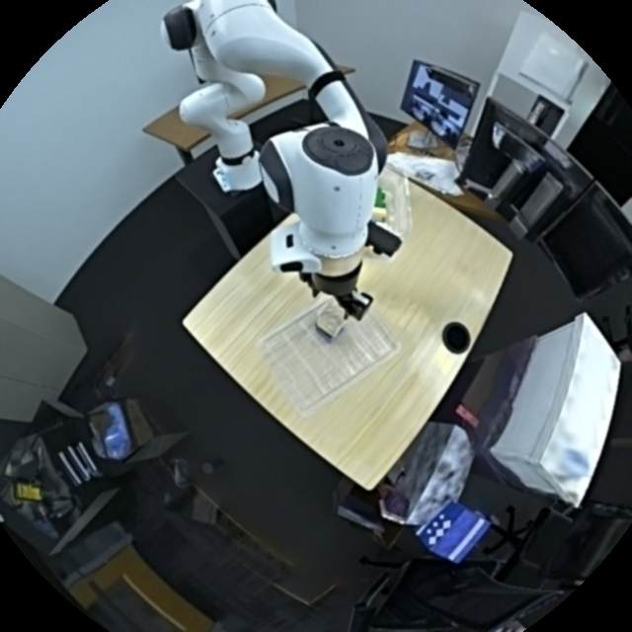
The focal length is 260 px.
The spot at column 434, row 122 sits 78.8 cm from the camera.
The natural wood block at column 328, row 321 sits 55.7 cm from the camera.
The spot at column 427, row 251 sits 73.1 cm from the camera.
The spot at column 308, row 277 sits 48.6 cm from the camera.
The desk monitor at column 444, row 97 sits 65.4 cm from the camera.
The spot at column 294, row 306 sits 68.5 cm from the camera.
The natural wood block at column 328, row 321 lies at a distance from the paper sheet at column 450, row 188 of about 78.4 cm.
